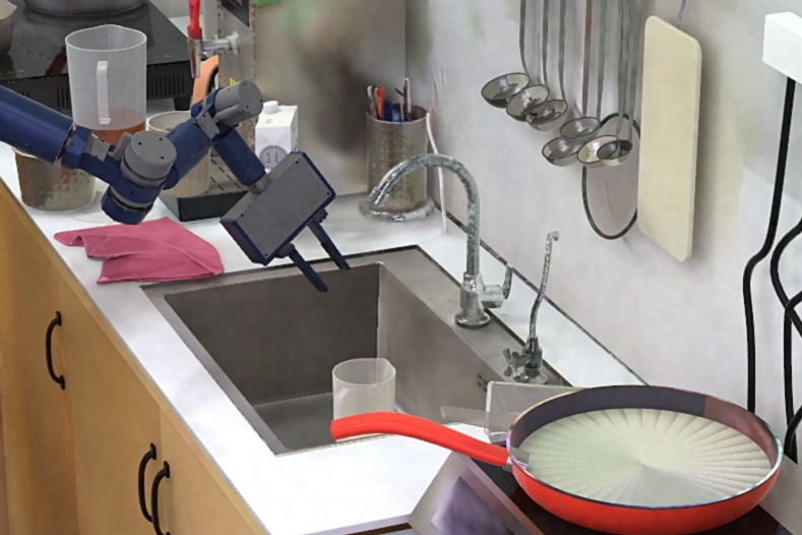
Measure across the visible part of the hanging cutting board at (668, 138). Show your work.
Physical size ≈ 29.9 cm
Endpoints: (664, 248), (674, 26)
Size in pixels = sqrt((674 - 664)^2 + (248 - 26)^2) = 222 px
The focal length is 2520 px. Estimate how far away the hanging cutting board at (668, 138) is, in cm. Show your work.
Depth = focal length * physical size / size in pixels = 2520 * 29.9 / 222 = 339.4 cm
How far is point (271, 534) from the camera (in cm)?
305.4
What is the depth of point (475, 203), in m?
3.581
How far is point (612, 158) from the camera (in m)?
3.353
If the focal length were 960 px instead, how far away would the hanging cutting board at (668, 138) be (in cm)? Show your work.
Depth = focal length * physical size / size in pixels = 960 * 29.9 / 222 = 129.3 cm
